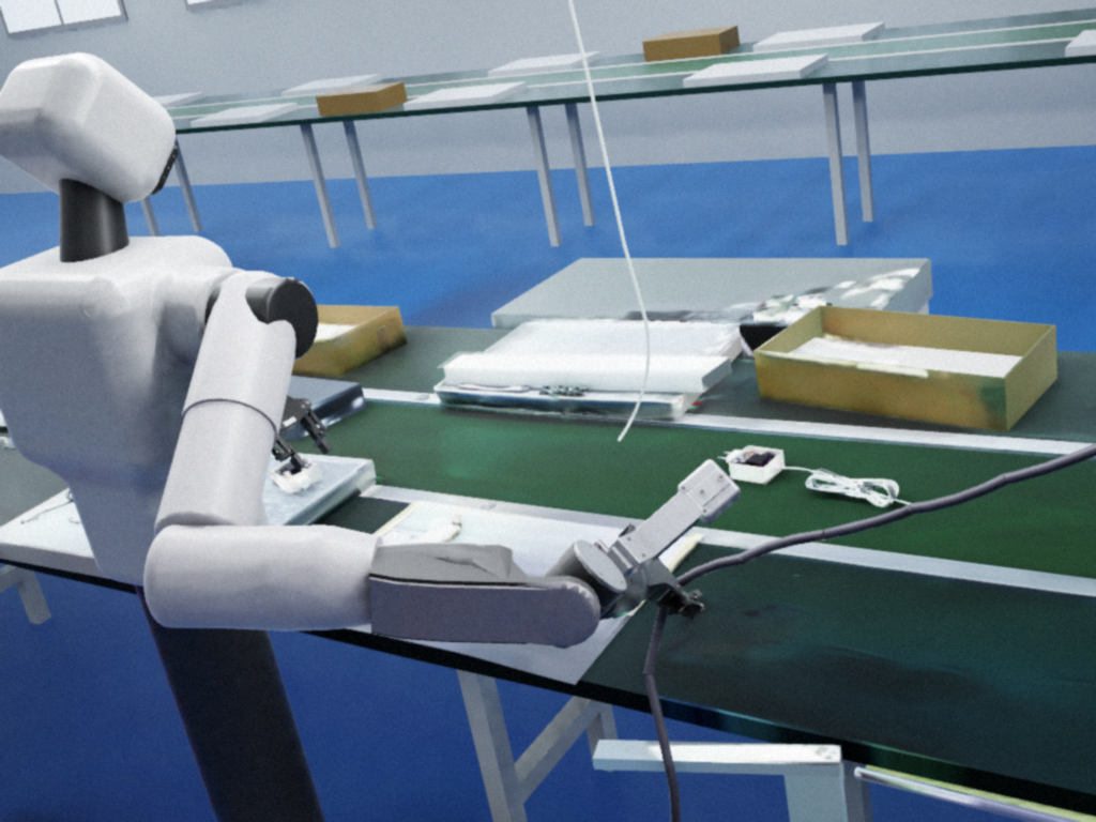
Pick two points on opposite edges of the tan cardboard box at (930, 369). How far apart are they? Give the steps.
True size ≈ 44.4 cm
Opposite edges: (754, 354), (1055, 380)
Size in pixels = sqrt((1055 - 754)^2 + (380 - 354)^2) = 302 px
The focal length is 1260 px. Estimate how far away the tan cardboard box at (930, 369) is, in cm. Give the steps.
Depth = focal length * true size / size in pixels = 1260 * 44.4 / 302 = 185.2 cm
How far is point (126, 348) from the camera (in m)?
1.255
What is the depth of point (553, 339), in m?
2.359
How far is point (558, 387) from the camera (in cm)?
212.3
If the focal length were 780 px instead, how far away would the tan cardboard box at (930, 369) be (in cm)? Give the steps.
Depth = focal length * true size / size in pixels = 780 * 44.4 / 302 = 114.7 cm
